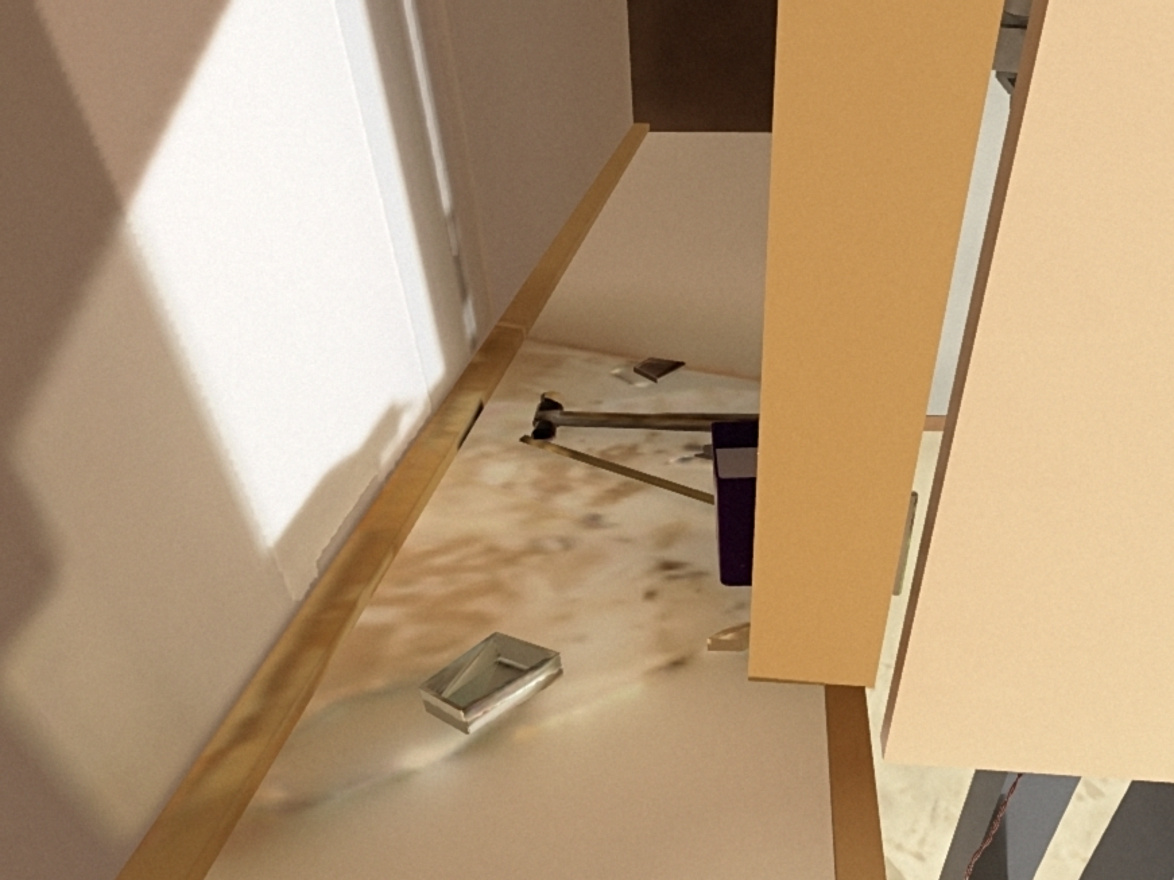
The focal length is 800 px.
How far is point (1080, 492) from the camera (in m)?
0.437
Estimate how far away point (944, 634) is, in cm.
51.0
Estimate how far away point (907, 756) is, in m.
0.587
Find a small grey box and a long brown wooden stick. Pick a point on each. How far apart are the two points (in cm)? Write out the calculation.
Small grey box: at (514, 661), depth ≈ 52.6 cm
Long brown wooden stick: at (657, 481), depth ≈ 68.8 cm
Offset in the image plane ≈ 15.3 cm
Depth offset = 68.8 − 52.6 = 16.2 cm
Distance = √(offset in the image plane² + depth offset²) = √(15.3² + 16.2²) = 22.3 cm
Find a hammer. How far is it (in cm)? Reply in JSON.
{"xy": [545, 415], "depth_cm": 75.9}
